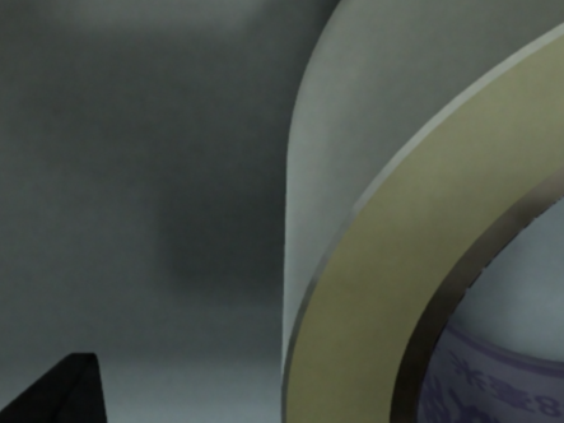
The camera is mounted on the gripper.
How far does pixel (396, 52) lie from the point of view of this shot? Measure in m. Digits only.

0.099

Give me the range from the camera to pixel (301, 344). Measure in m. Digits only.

0.096

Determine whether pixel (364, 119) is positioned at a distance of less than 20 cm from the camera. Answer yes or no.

Yes

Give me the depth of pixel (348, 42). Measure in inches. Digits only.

4.6

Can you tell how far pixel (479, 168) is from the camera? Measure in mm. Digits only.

84

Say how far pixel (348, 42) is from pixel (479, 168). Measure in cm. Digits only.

3.6

